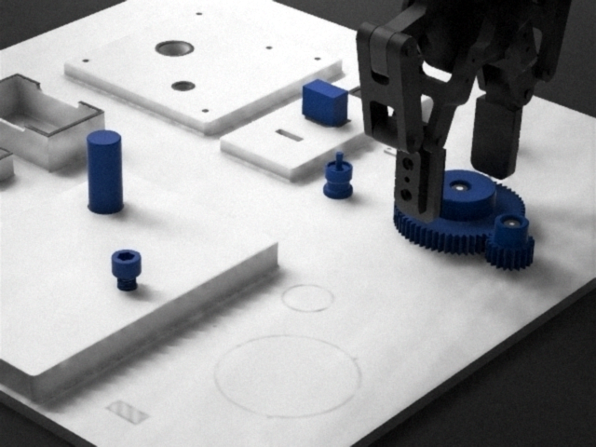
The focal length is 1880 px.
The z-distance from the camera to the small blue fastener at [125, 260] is 81.7 cm.
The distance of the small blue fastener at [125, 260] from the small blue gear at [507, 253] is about 17.7 cm.
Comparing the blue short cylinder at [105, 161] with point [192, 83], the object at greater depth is point [192, 83].
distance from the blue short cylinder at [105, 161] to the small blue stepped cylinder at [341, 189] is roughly 12.4 cm
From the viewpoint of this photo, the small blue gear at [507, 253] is 86.1 cm away.
